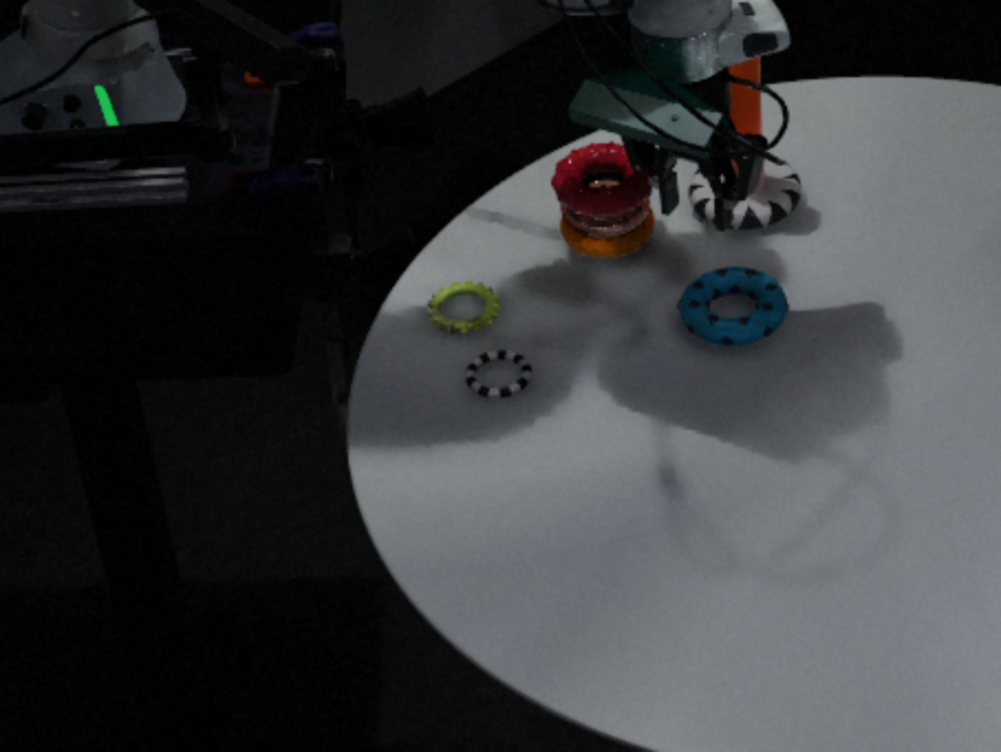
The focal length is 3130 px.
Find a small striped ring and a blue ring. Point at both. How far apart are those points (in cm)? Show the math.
Small striped ring: pixel (470, 378), depth ≈ 280.6 cm
Blue ring: pixel (748, 287), depth ≈ 283.6 cm
Difference across the image ≈ 26.6 cm
Depth difference = 283.6 - 280.6 = 3.0 cm
Straight-line distance = √(difference across the image² + depth difference²) = √(26.6² + 3.0²) = 26.8 cm
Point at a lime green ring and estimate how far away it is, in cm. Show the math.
Location: (470, 287)
Edge pixels: (428, 313), (497, 303)
Size in pixels = √((497 - 428)² + (313 - 303)²) = 70 px
Actual size ≈ 6.5 cm
Depth = focal length × actual size / size in pixels = 3130 × 6.5 / 70 = 290.6 cm
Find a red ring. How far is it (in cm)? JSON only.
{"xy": [620, 197], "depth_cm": 287.3}
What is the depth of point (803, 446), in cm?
269.7
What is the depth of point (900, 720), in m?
2.45
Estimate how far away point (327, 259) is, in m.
3.04
